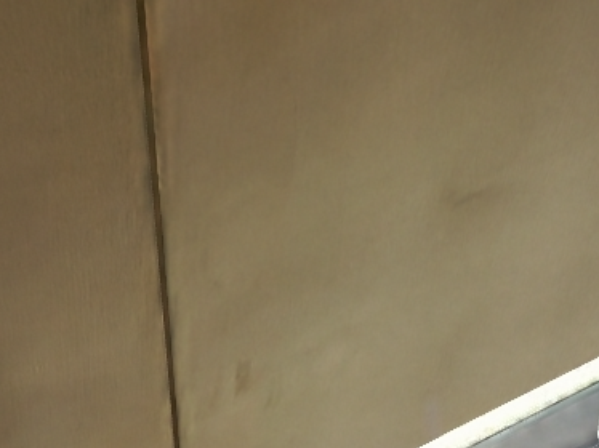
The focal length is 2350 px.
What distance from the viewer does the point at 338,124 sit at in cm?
101.6

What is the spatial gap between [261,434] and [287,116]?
13.09 inches

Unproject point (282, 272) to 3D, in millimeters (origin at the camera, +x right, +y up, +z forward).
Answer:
(-8, -23, 1115)

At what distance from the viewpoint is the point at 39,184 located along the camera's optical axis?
0.931 m

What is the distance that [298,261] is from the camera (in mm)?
1114

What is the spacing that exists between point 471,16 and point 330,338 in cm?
26.9

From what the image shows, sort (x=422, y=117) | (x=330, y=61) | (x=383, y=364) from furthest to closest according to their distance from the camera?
1. (x=383, y=364)
2. (x=422, y=117)
3. (x=330, y=61)

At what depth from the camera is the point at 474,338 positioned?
1.320 m

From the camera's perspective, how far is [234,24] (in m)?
0.902

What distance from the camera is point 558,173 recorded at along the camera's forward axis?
3.884ft

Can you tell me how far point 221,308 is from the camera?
1114mm

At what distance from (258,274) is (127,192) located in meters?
0.144

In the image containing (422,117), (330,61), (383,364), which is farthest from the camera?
(383,364)

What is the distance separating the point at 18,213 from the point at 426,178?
0.789 ft

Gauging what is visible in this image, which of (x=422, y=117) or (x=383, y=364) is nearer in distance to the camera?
(x=422, y=117)

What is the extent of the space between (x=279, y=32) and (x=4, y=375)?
0.233m

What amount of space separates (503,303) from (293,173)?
295 millimetres

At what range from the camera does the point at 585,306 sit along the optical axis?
1.368m

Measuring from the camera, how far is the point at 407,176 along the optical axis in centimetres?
109.6

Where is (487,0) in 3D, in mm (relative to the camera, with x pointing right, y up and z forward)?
(79, 94, 990)

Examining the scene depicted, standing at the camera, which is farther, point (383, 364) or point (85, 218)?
point (383, 364)

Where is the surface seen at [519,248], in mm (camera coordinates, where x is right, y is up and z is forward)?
(116, -13, 1242)
